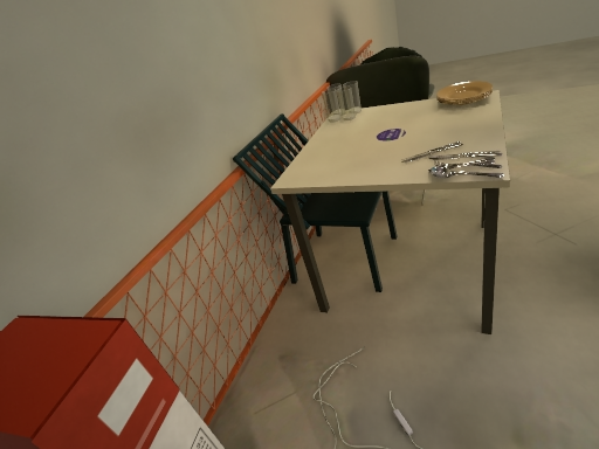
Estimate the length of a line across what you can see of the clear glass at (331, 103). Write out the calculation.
Physical span ≈ 16.5 cm
Endpoints: (328, 88), (335, 121)
Span in the image = √((335 − 328)² + (121 − 88)²) = 34 px
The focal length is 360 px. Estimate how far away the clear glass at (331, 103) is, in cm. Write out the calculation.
Depth = focal length × physical span ÷ span in the image = 360 × 16.5 ÷ 34 = 174.7 cm
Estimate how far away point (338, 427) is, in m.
1.315
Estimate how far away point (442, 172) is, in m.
1.146
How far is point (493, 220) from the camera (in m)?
1.166
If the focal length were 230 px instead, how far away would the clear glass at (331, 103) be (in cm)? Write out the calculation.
Depth = focal length × physical span ÷ span in the image = 230 × 16.5 ÷ 34 = 111.6 cm
